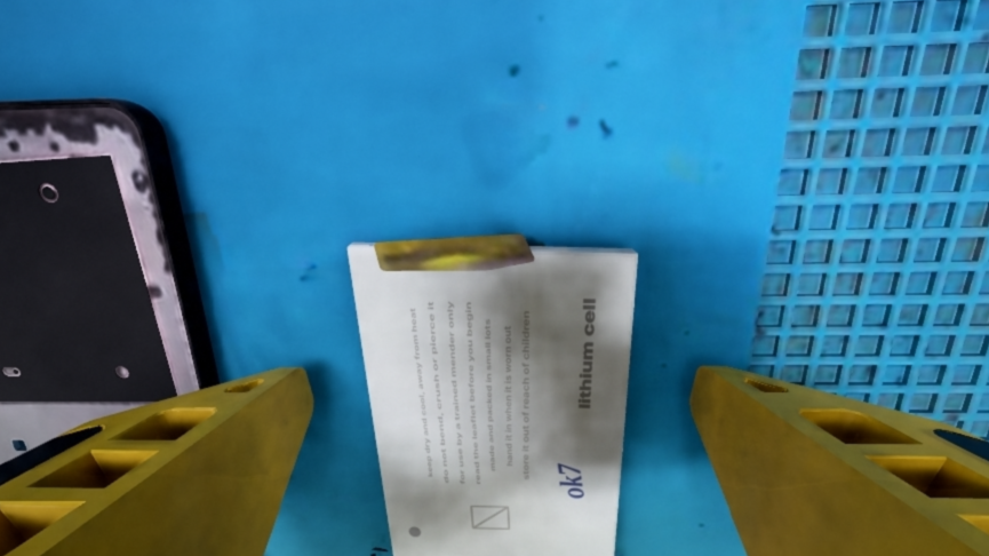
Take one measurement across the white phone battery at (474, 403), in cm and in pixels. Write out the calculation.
Physical size ≈ 6.4 cm
Endpoints: (370, 400), (625, 409)
Size in the image = √((625 − 370)² + (409 − 400)²) = 255 px
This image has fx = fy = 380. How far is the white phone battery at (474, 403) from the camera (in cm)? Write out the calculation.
Distance from the camera = focal length × physical size / size in the image = 380 × 6.4 / 255 = 9.5 cm
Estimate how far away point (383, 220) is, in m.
0.092
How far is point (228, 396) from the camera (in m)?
0.076
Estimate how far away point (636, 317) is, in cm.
9.6
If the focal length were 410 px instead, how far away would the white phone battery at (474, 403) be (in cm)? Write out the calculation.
Distance from the camera = focal length × physical size / size in the image = 410 × 6.4 / 255 = 10.3 cm
